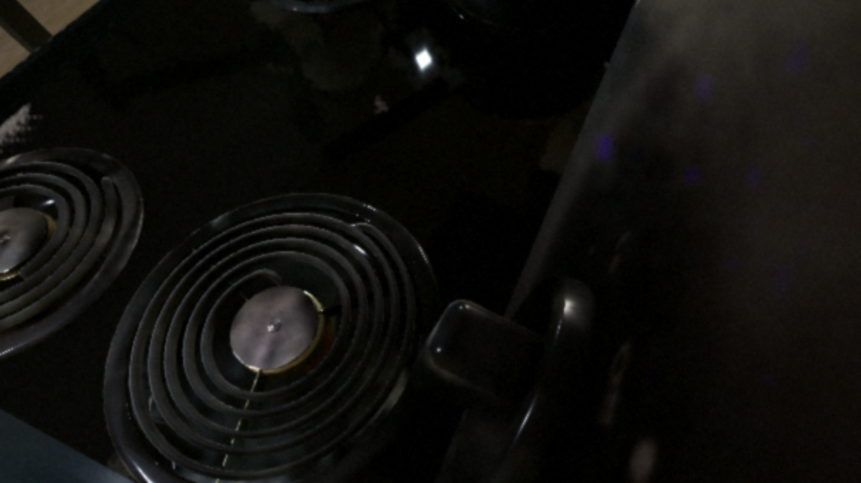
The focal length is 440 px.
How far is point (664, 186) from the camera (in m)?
0.070
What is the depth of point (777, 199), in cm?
4.1
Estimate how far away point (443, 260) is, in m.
0.338
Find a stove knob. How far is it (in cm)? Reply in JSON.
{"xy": [547, 380], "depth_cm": 6.2}
